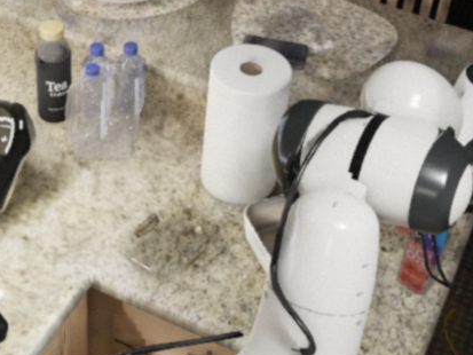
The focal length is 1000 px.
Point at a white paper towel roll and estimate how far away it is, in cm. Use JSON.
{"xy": [242, 110], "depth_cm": 178.5}
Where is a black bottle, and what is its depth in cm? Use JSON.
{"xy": [53, 91], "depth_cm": 202.7}
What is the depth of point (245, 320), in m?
1.716
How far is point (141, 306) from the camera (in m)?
1.750
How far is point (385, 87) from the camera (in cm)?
111.5
